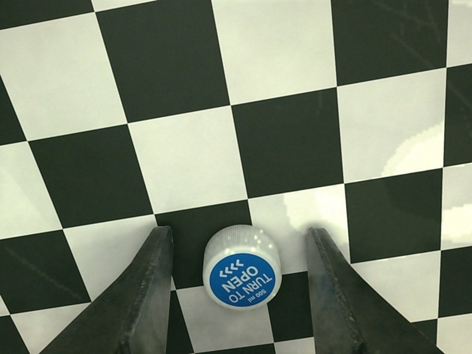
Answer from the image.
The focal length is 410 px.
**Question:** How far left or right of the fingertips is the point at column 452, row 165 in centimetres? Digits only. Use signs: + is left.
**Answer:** -7.8

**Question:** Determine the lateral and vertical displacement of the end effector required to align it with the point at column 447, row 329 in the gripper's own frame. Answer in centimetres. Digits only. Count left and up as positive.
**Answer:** -9.3, -4.3

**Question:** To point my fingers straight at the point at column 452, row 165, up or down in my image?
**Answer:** up

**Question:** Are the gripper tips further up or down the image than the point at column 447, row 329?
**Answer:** up

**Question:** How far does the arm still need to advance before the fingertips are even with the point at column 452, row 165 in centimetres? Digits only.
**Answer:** 0.5

